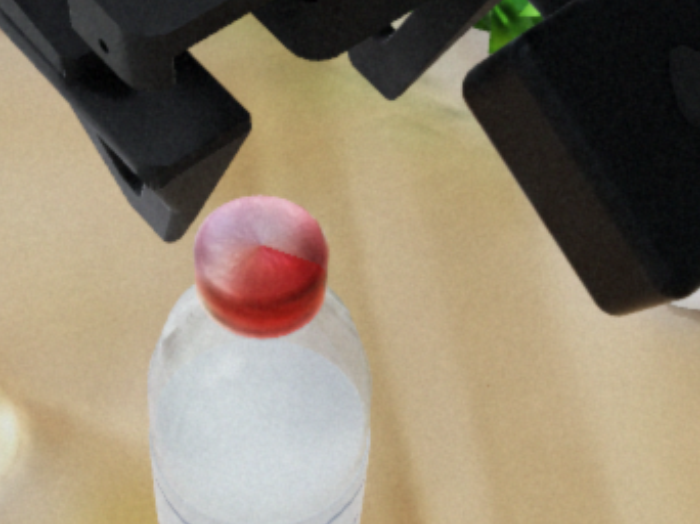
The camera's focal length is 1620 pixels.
[INFO] which nearer the surface at x=52, y=68 or the surface at x=508, y=158: surface at x=508, y=158
[INFO] the water bottle at x=285, y=473 depth estimate (inches): 16.8
[INFO] farther of the surface at x=146, y=19 and the surface at x=166, y=498: surface at x=166, y=498
[INFO] deeper object, the surface at x=649, y=44 vs the surface at x=224, y=105: surface at x=224, y=105
[INFO] the surface at x=205, y=99 camera range (inches): 10.3
[INFO] distance from the surface at x=224, y=105 to the water bottle at x=285, y=473 (inches): 7.2
